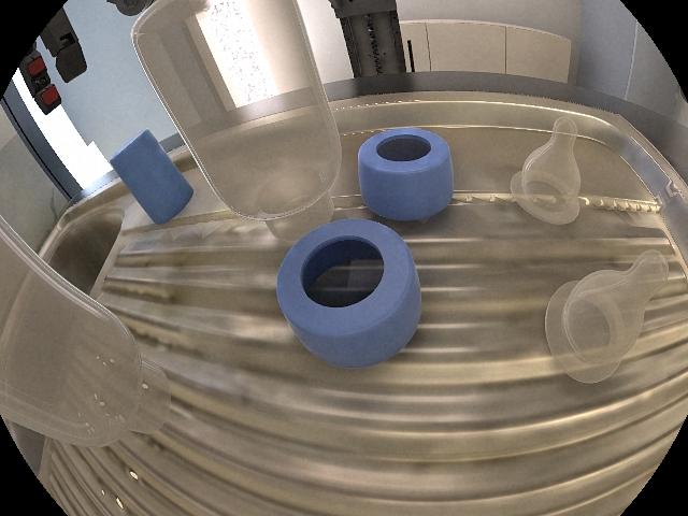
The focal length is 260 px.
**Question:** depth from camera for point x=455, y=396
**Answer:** 6.6cm

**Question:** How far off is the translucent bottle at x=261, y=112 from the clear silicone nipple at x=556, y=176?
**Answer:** 11.0cm

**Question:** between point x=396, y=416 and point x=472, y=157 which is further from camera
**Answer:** Point x=472, y=157

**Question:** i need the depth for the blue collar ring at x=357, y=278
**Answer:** 6.9cm

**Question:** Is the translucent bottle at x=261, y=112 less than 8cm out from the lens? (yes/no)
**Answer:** Yes

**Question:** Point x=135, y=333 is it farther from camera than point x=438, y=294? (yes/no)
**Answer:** Yes

